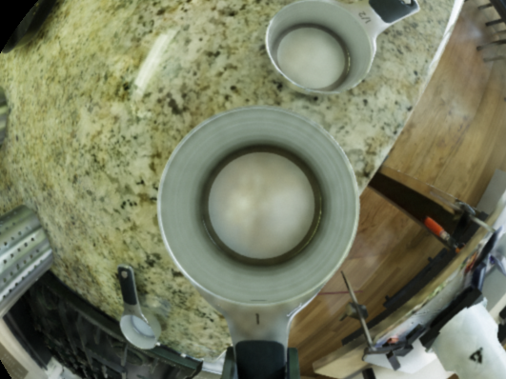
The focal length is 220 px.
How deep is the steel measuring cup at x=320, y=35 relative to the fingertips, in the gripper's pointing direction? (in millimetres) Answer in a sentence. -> Counting only the direction the gripper points, the steel measuring cup at x=320, y=35 is ahead of the jaw tips by 88 millimetres.
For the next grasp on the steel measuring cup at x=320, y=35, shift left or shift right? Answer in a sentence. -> To line up with the steel measuring cup at x=320, y=35, the gripper must shift right.
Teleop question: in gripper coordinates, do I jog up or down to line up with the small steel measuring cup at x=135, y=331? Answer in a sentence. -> In the gripper's frame, the vertical direction toward the small steel measuring cup at x=135, y=331 is down.
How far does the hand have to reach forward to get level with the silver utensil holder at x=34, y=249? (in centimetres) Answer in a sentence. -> The fingertips would draw even with the silver utensil holder at x=34, y=249 after a forward move of 7.0 centimetres.
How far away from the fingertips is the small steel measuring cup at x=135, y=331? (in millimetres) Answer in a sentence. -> The gap from the gripper tips to the small steel measuring cup at x=135, y=331 is around 259 millimetres.
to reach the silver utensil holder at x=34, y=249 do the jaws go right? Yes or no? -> no
